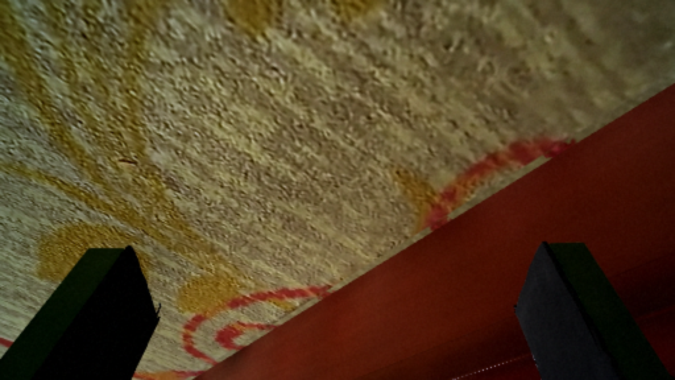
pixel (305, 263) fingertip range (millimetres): 172
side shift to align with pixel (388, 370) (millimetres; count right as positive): +27
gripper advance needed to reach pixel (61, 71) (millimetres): 112
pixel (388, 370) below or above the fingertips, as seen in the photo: below
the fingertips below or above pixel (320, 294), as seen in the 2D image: above
